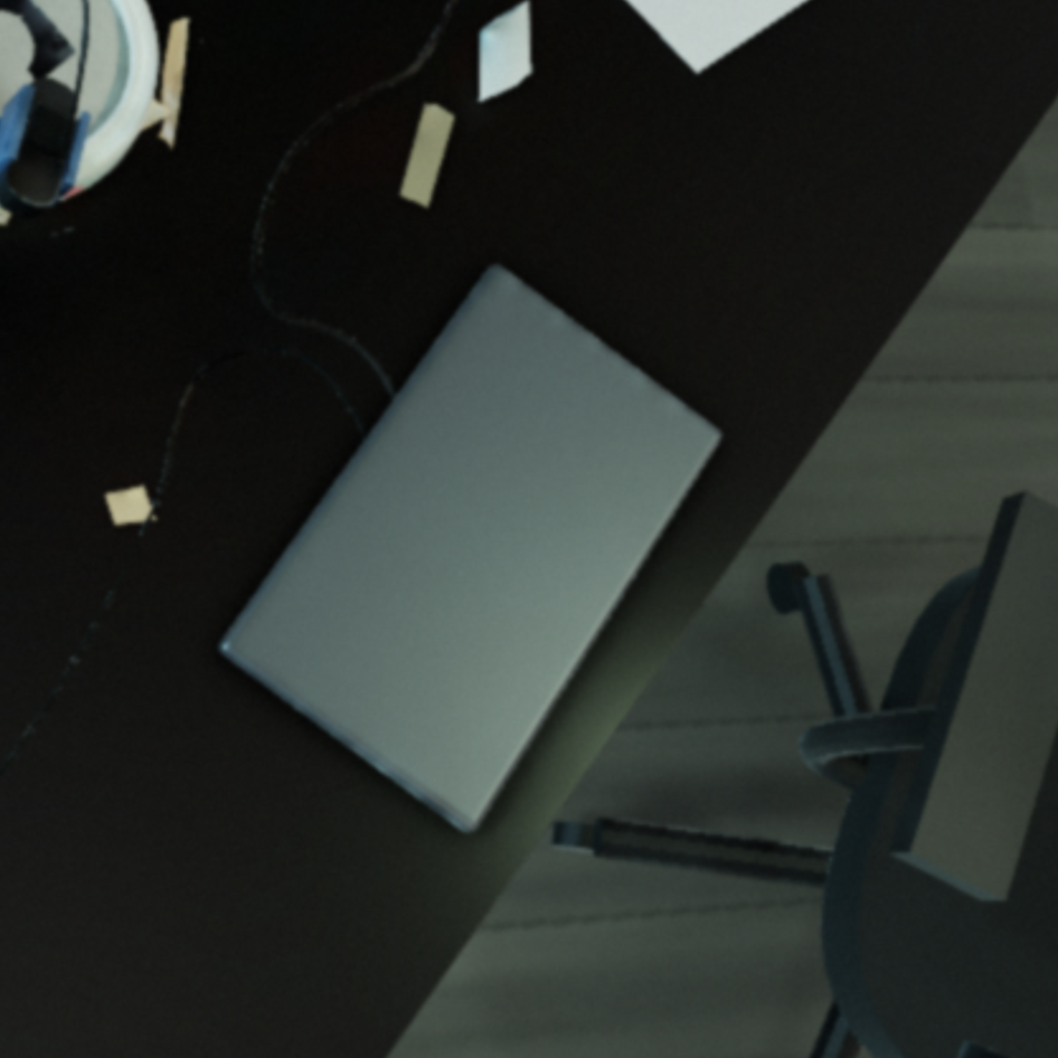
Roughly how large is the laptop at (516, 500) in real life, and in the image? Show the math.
Real size ≈ 28.9 cm
Opposite edges: (343, 742), (620, 355)
Size in pixels = √((620 − 343)² + (742 − 355)²) = 476 px
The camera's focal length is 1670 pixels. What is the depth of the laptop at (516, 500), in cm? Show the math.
Distance from the camera = focal length × real size / size in pixels = 1670 × 28.9 / 476 = 101.4 cm
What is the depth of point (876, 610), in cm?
184.5
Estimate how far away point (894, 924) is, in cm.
125.0
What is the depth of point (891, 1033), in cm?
122.9
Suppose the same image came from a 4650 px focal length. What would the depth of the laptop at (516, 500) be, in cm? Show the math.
Distance from the camera = focal length × real size / size in pixels = 4650 × 28.9 / 476 = 282.3 cm
